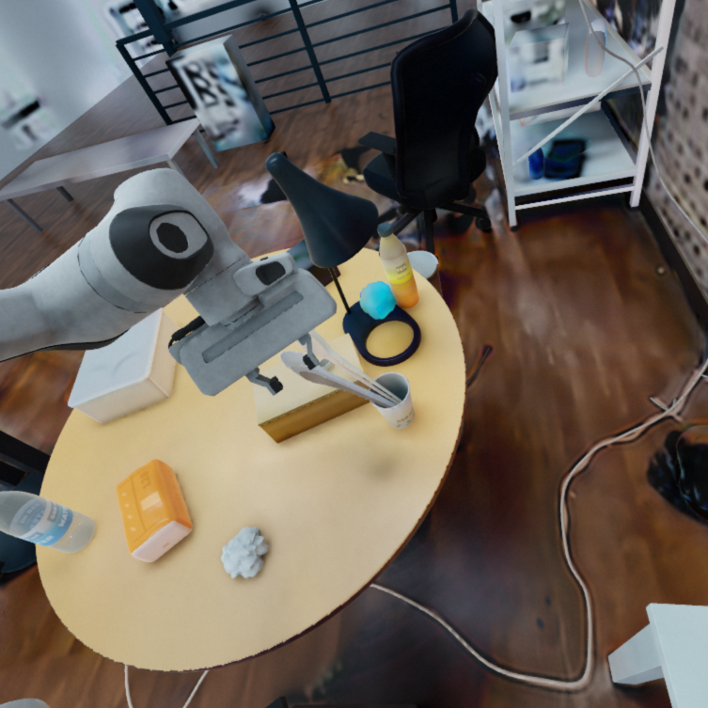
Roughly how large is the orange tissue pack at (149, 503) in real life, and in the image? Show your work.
Real size ≈ 17.0 cm
Edge pixels: (138, 468), (165, 552)
Size in the image = sqrt((165 - 138)^2 + (552 - 468)^2) = 88 px
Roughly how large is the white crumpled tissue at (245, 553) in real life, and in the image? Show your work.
Real size ≈ 6.9 cm
Edge pixels: (232, 539), (260, 569)
Size in the image = sqrt((260 - 232)^2 + (569 - 539)^2) = 41 px
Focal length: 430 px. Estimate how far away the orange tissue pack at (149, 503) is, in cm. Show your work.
Distance from the camera = focal length * real size / size in the image = 430 * 17.0 / 88 = 83.1 cm
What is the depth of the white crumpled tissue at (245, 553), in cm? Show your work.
Distance from the camera = focal length * real size / size in the image = 430 * 6.9 / 41 = 72.4 cm
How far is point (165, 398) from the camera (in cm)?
105.1
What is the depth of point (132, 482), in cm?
82.7
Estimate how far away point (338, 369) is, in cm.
85.9
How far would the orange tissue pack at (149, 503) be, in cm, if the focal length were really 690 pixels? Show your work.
Distance from the camera = focal length * real size / size in the image = 690 * 17.0 / 88 = 133.3 cm
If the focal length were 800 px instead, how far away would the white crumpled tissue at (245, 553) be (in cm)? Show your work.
Distance from the camera = focal length * real size / size in the image = 800 * 6.9 / 41 = 134.6 cm
